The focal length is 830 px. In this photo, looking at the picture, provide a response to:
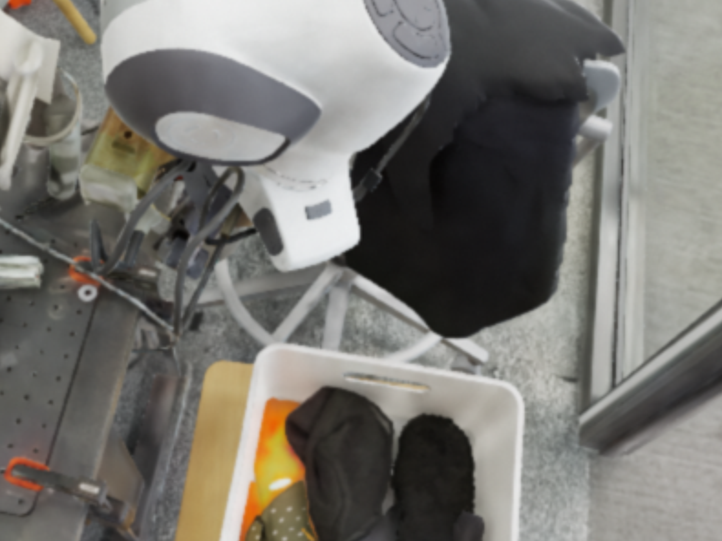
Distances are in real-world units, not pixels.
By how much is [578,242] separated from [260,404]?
1.270 m

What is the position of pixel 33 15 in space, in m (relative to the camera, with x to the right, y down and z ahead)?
(-0.830, -0.644, 2.111)

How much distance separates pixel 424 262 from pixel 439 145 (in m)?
0.234

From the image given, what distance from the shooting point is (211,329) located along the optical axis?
5.844 feet

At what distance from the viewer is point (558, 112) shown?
27.22 inches

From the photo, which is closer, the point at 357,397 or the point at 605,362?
the point at 357,397

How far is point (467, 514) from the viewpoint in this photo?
0.906 meters

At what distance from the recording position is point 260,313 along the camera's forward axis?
71.40 inches

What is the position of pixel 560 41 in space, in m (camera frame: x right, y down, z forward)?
(0.159, -0.182, 0.677)

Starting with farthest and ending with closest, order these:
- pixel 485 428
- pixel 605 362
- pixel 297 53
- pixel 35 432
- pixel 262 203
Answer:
1. pixel 605 362
2. pixel 485 428
3. pixel 35 432
4. pixel 262 203
5. pixel 297 53

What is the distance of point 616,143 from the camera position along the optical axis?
2.062 m

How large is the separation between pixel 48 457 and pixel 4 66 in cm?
38.1

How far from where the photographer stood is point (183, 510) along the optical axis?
3.128ft

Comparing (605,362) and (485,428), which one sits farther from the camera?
(605,362)

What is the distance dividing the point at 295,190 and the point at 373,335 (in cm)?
130.8

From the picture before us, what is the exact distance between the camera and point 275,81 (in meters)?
0.420

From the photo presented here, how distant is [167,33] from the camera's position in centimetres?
39.6
